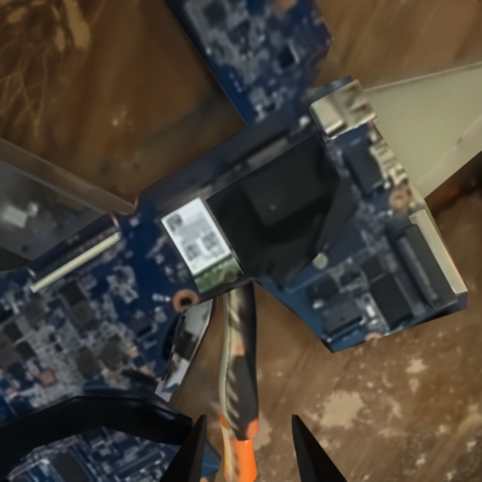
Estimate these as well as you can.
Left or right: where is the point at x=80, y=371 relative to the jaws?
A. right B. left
B.
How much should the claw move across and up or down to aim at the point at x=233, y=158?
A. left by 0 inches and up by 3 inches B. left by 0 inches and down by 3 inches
A.
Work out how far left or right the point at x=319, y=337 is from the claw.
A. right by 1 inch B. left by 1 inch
A.
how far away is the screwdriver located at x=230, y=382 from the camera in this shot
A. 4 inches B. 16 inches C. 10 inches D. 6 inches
A.
